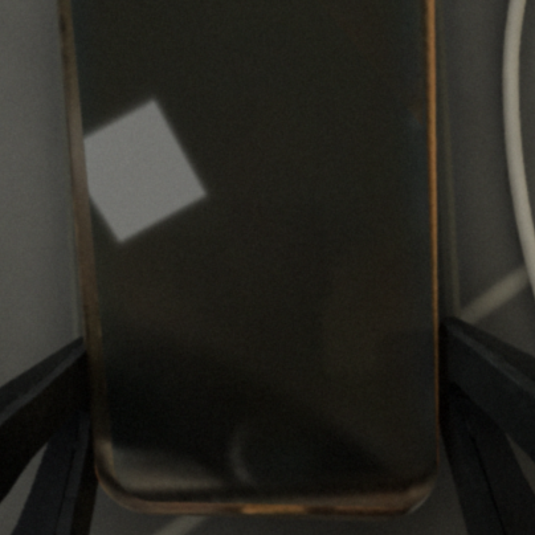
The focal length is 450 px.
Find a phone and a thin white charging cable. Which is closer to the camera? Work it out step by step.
Phone: at (313, 57), depth ≈ 8.5 cm
Thin white charging cable: at (511, 70), depth ≈ 10.7 cm
Comparison: 8.5 < 10.7
Answer: phone
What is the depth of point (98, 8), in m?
0.09
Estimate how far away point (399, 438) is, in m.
0.09
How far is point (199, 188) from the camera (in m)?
0.09
